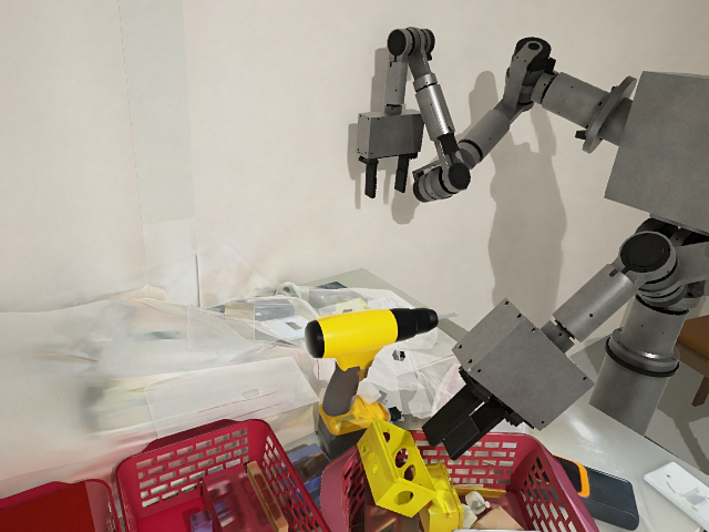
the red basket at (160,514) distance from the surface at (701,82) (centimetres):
105.1
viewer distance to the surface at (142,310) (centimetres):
85.5
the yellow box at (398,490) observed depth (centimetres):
53.3
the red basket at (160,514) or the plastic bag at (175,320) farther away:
plastic bag
